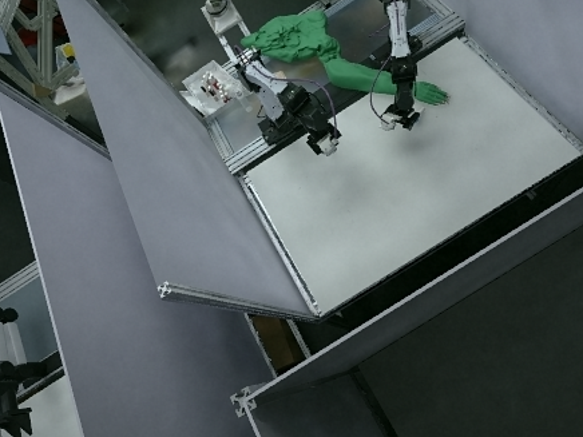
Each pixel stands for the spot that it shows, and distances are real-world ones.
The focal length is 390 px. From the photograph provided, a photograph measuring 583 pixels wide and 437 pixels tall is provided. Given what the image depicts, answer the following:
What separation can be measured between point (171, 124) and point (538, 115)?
1.355 metres

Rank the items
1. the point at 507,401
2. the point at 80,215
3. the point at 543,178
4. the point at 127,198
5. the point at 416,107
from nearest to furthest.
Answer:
the point at 127,198 → the point at 80,215 → the point at 507,401 → the point at 543,178 → the point at 416,107

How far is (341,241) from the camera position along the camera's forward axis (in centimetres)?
154.3

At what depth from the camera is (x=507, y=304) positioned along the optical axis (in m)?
1.307

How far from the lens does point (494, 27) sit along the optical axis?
154.0 centimetres

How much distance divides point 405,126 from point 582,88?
598 mm

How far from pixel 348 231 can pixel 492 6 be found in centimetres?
103.1

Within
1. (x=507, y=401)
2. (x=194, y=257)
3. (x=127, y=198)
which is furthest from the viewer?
(x=507, y=401)

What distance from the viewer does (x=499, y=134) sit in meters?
1.493

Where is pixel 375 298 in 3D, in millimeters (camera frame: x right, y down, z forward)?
(502, 480, 2340)

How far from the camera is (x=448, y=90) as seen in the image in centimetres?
161.1

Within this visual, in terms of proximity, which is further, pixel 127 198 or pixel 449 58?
pixel 449 58

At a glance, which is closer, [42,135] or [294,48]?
[42,135]

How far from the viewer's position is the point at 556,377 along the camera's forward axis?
3.953 feet

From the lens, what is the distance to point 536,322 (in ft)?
4.153

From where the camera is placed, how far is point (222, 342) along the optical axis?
1.240 meters

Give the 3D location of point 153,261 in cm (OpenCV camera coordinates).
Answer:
(-23.8, 7.4, 68.8)

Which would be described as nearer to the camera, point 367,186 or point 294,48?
point 367,186

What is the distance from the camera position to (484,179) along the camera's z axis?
1456 millimetres

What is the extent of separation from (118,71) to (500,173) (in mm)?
1333

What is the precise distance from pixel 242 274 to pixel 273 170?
753 mm

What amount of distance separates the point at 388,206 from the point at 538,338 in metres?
0.671

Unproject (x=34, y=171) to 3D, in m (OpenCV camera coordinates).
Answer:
(-0.564, -0.103, 0.887)
